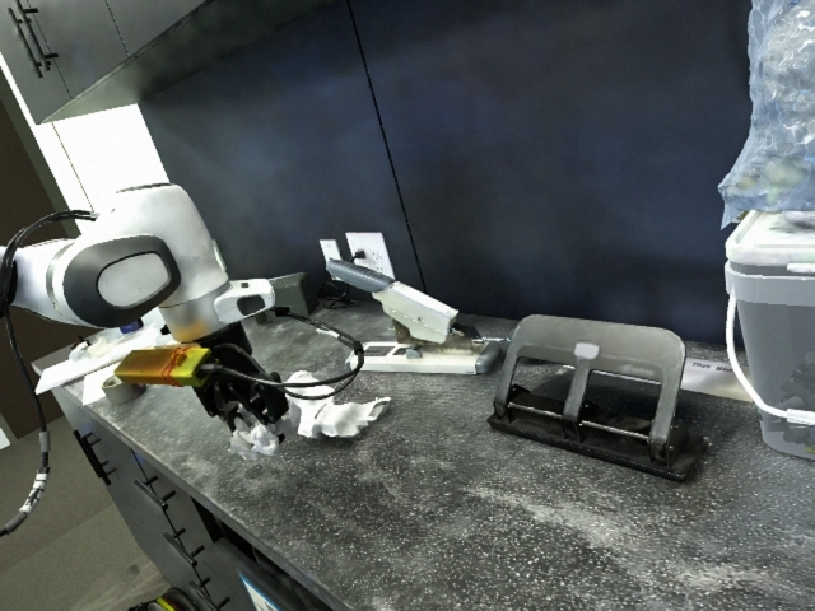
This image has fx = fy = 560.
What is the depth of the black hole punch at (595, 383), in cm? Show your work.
True size ≈ 23.0 cm
Edges: (505, 358), (676, 407)
Size in the image = √((676 - 505)² + (407 - 358)²) = 178 px
Depth = focal length · true size / size in the image = 560 · 23.0 / 178 = 72.4 cm
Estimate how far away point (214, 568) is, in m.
1.130
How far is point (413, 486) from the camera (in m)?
0.731
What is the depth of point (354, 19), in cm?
106.9
